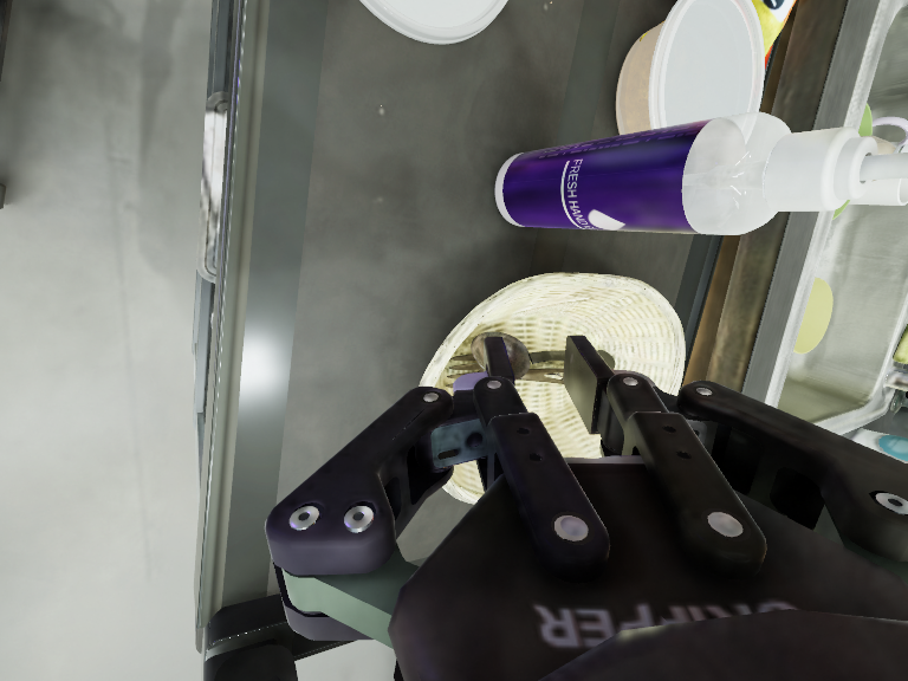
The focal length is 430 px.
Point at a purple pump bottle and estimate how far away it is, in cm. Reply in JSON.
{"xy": [722, 169], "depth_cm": 15.9}
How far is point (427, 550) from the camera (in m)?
0.33
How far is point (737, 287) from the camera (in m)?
0.46
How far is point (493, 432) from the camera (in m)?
0.10
